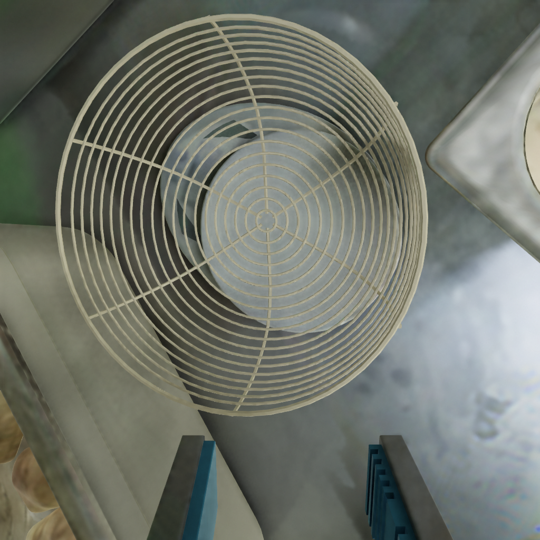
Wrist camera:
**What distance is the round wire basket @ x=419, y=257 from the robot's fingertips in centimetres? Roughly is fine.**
9

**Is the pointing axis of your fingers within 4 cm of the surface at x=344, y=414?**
no

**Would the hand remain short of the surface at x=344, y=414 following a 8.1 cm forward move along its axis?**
yes

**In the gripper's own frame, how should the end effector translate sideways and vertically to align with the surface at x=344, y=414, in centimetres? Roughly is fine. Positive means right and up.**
(4, -7)

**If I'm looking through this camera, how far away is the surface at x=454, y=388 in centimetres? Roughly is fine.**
28

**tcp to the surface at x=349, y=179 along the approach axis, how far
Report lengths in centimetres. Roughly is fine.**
14

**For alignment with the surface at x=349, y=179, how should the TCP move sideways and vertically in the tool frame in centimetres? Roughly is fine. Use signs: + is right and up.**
(3, 7)

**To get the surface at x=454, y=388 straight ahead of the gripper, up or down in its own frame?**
down

